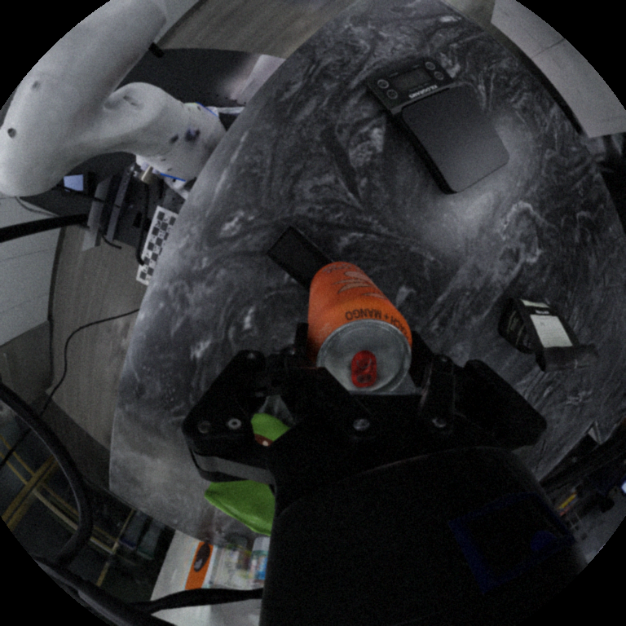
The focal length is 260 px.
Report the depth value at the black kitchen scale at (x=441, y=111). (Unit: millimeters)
Estimated at 226 mm.

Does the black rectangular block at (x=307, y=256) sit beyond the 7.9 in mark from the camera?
yes

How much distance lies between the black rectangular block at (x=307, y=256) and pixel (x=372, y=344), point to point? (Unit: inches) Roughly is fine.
The distance is about 7 in.

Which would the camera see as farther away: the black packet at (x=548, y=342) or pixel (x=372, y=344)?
The black packet at (x=548, y=342), by depth.

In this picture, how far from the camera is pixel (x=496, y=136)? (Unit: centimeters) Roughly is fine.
About 23 cm.

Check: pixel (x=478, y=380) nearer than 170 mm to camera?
yes

